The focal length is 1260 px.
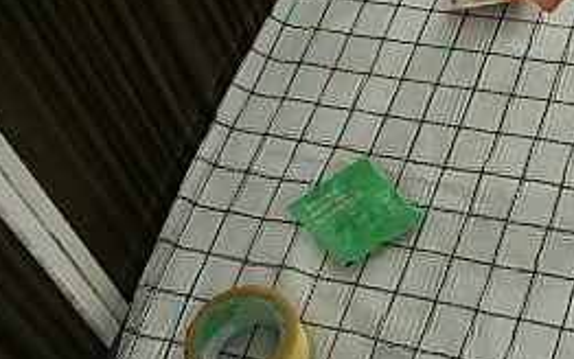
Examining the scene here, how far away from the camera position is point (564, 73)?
47.82 inches

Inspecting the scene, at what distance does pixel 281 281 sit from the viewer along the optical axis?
3.801ft

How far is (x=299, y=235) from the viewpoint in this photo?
1182 millimetres

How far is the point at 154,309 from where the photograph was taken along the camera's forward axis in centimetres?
118.2

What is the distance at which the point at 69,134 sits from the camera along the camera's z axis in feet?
3.84

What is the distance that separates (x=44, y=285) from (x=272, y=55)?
0.35 metres

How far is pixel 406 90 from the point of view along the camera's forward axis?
1257 millimetres

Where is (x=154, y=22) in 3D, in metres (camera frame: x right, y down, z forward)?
(-0.134, -0.159, 1.294)

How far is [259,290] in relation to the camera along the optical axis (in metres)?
1.11

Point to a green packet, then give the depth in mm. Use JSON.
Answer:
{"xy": [356, 228], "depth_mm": 1158}

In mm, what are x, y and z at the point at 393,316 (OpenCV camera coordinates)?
(94, 120, 1109)

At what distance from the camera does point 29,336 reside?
1127 mm

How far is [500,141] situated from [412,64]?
14.1 cm
